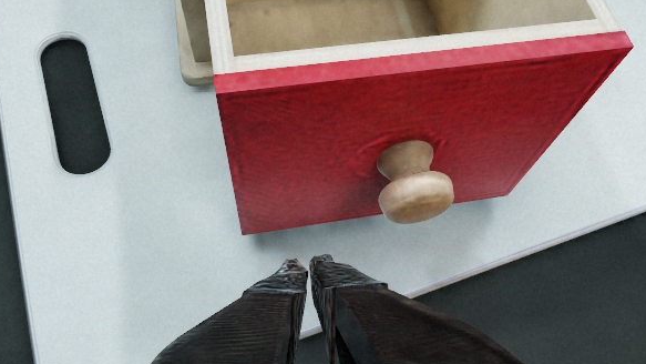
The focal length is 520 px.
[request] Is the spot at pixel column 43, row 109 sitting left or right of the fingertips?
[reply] left
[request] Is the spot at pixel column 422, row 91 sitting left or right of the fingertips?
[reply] right
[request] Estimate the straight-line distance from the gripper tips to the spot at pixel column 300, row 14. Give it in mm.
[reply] 154 millimeters
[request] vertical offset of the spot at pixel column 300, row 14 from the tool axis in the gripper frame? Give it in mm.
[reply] 43 millimeters up
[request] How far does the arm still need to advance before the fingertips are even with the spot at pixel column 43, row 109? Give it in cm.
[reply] 11.6 centimeters
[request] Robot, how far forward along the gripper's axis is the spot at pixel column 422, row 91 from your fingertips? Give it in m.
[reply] 0.016 meters
